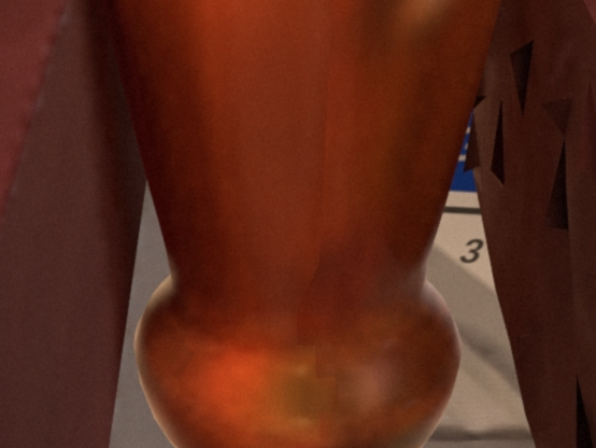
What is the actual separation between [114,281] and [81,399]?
12mm

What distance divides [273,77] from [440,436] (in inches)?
4.81

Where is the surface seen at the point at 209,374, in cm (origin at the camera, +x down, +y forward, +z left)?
(0.7, 6.3, 0.4)

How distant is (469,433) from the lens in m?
0.170

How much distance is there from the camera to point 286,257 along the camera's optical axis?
5.8 centimetres

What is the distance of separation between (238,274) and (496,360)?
108 mm

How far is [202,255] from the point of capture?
6.0 centimetres

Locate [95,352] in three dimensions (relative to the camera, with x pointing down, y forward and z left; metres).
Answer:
(0.006, 0.057, 0.009)

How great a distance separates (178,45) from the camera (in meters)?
0.053

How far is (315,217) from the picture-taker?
5.6 cm

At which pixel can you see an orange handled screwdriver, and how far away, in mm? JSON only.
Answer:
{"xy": [295, 292], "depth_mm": 59}

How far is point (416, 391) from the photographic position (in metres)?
0.063

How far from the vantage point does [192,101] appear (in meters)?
0.054

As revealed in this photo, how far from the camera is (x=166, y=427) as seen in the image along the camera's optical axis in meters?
0.065
